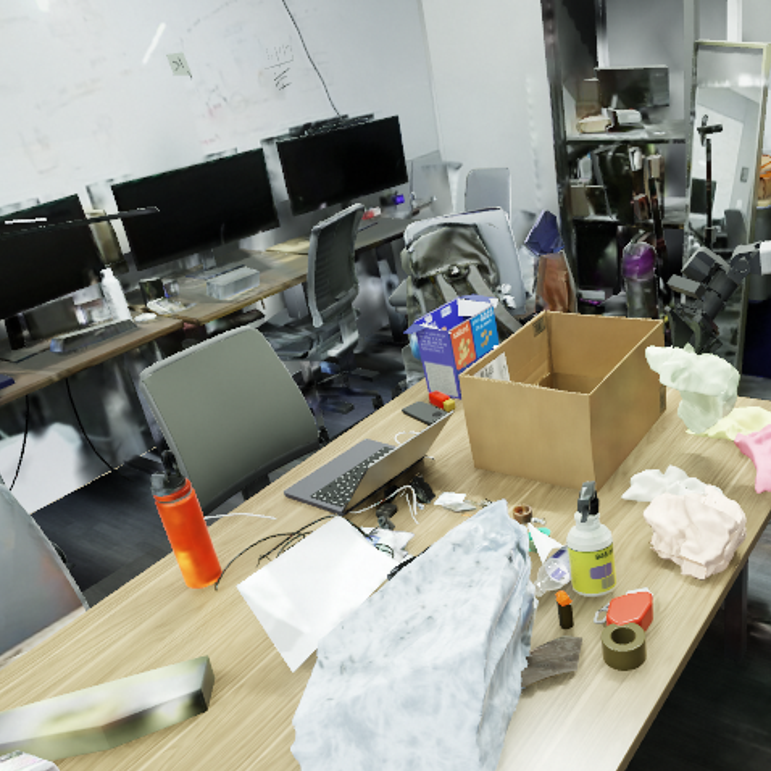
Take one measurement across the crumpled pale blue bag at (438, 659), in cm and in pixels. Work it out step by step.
Physical size: about 33.7 cm
Endpoints: (335, 627), (520, 685)
Size in the image = sqrt((520 - 335)^2 + (685 - 627)^2) = 194 px
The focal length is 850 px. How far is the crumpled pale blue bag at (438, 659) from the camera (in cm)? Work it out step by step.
Distance = focal length * physical size / size in the image = 850 * 33.7 / 194 = 147.7 cm
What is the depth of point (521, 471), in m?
2.12
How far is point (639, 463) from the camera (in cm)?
212.2
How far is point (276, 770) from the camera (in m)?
1.41
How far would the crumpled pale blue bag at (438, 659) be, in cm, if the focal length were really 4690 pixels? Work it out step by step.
Distance = focal length * physical size / size in the image = 4690 * 33.7 / 194 = 814.7 cm
